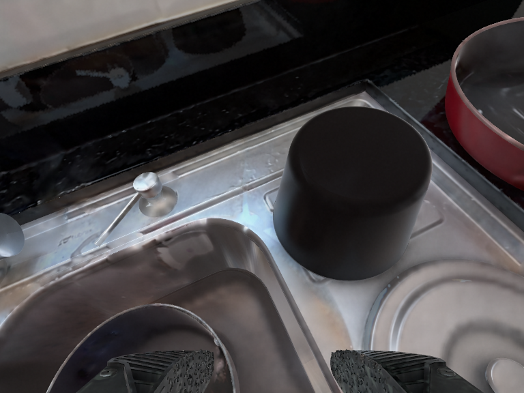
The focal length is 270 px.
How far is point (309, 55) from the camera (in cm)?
39.1
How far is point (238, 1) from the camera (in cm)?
30.9
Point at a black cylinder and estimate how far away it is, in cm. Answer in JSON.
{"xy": [351, 234], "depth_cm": 20.1}
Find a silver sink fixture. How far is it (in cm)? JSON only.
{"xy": [151, 183], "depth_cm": 28.6}
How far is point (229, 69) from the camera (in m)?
0.356
